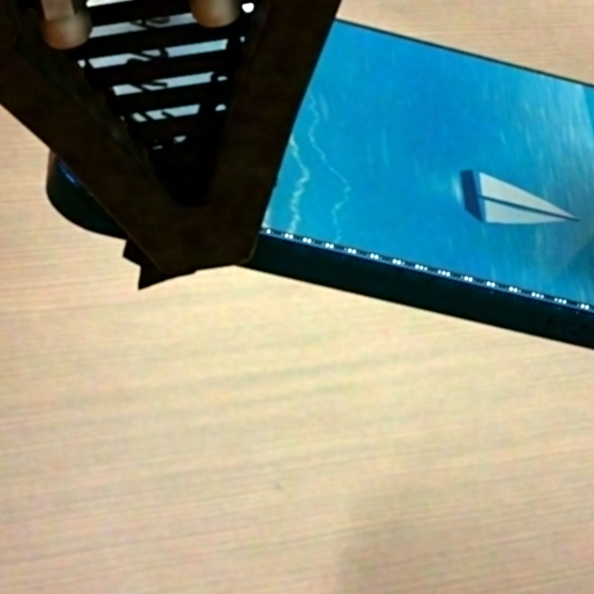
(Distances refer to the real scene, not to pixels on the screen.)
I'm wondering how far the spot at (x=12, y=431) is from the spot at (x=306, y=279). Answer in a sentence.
Going straight from the spot at (x=306, y=279) to the spot at (x=12, y=431) covers 10.9 centimetres.
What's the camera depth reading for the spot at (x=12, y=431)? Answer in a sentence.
From where the picture was taken, the spot at (x=12, y=431) is about 48.5 centimetres away.
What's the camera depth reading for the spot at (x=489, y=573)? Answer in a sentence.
The z-distance from the camera to the spot at (x=489, y=573) is 49.8 centimetres.
